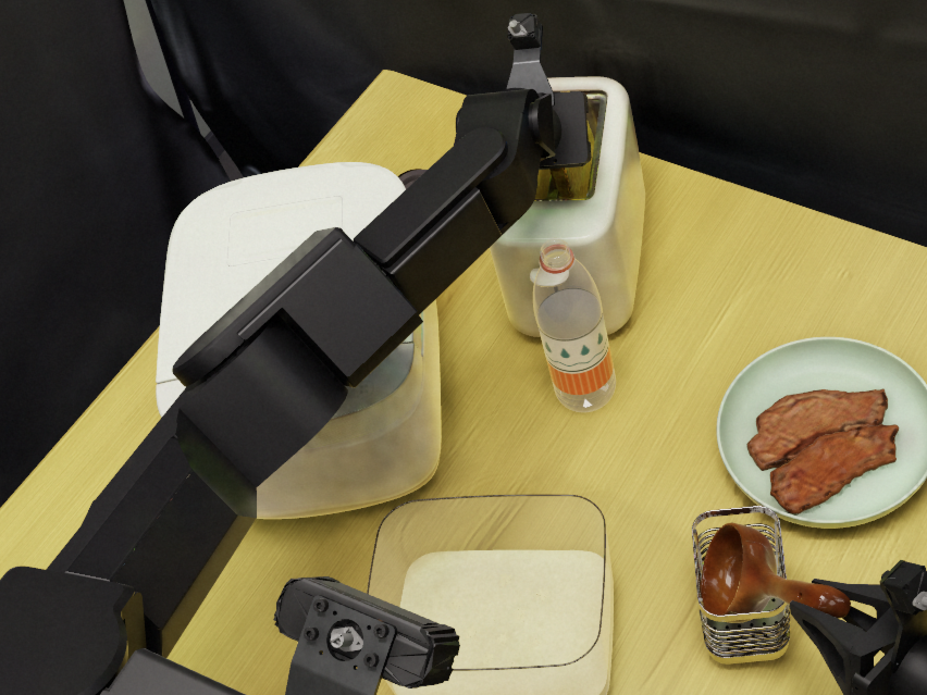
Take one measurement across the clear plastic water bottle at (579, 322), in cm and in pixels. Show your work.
Physical size ≈ 6.1 cm
Edges: (539, 333), (603, 317)
Size in the image = sqrt((603 - 539)^2 + (333 - 317)^2) = 66 px
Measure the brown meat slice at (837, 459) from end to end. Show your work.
Physical size ≈ 13.9 cm
Edges: (773, 497), (897, 426)
Size in the image = sqrt((897 - 773)^2 + (497 - 426)^2) = 143 px
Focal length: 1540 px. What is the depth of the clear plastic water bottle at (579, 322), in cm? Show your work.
Distance = focal length * physical size / size in the image = 1540 * 6.1 / 66 = 142.3 cm
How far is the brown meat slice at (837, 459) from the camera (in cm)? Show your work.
Distance = focal length * physical size / size in the image = 1540 * 13.9 / 143 = 149.7 cm
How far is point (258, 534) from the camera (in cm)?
147.8
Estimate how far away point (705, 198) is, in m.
1.69
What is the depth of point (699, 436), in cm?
149.2
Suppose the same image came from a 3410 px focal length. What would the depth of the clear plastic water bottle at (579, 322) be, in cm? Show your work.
Distance = focal length * physical size / size in the image = 3410 * 6.1 / 66 = 315.2 cm
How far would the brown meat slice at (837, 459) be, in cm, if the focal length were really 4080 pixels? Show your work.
Distance = focal length * physical size / size in the image = 4080 * 13.9 / 143 = 396.6 cm
